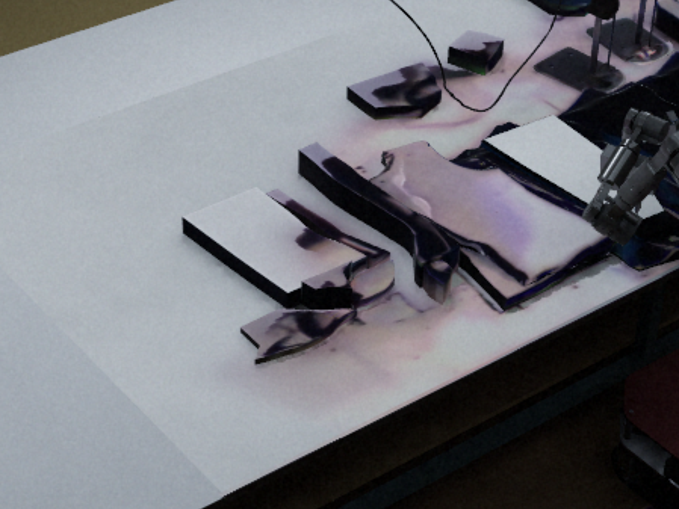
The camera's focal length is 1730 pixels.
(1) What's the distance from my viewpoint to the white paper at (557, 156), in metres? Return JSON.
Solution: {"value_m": 4.66}
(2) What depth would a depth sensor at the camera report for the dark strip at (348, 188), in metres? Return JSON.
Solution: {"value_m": 4.46}
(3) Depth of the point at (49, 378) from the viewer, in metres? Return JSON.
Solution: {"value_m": 3.96}
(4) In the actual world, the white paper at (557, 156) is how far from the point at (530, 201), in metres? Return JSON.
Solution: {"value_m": 0.24}
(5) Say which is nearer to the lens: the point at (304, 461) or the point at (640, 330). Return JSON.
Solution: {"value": "point at (304, 461)"}
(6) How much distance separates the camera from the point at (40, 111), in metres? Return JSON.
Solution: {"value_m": 4.88}
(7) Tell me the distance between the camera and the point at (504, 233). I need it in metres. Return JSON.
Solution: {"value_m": 4.36}
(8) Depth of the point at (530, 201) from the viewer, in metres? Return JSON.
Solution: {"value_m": 4.47}
